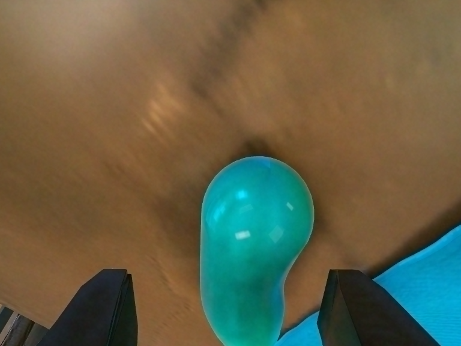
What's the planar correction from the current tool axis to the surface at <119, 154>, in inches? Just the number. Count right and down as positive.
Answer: -1.1, -1.6
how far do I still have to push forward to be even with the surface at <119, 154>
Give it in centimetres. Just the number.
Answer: 1.0
